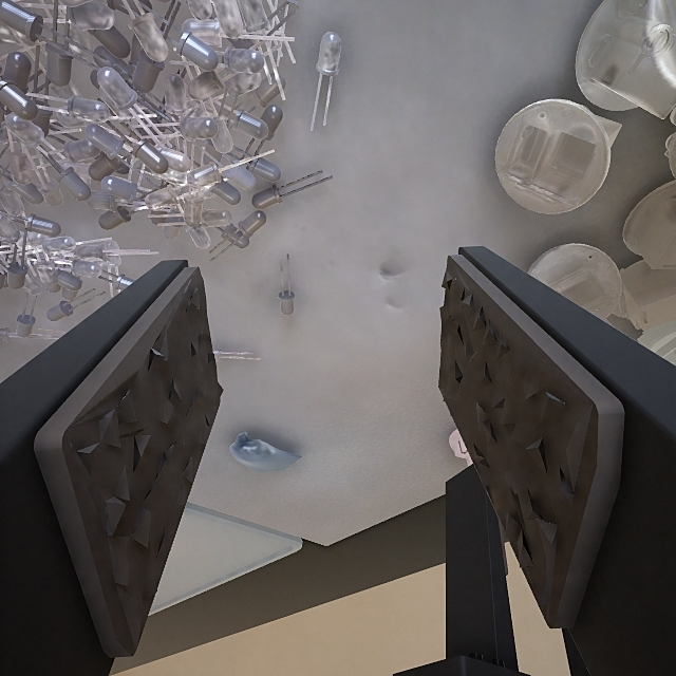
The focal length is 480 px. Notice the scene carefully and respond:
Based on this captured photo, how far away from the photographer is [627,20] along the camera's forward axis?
11.1 centimetres

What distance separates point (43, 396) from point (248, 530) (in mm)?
331

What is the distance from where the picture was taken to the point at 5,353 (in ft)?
0.64

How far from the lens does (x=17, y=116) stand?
0.11 metres

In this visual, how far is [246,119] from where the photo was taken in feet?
0.40

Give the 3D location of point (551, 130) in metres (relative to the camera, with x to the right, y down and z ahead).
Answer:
(0.055, -0.053, 0.124)

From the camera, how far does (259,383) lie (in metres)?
0.22

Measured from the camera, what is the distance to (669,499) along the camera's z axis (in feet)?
0.10

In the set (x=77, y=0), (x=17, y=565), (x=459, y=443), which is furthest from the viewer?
(x=459, y=443)

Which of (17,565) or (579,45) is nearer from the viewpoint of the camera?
(17,565)

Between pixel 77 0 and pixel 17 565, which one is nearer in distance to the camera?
pixel 17 565

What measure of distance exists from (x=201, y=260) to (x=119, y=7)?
7.5 centimetres

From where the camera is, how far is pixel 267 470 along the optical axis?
10.49 inches

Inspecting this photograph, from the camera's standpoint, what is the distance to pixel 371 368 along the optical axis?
0.21 meters

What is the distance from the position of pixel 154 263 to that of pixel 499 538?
159 mm

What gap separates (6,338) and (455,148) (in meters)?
0.17

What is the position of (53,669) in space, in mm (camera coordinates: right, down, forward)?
(-21, 24, 35)
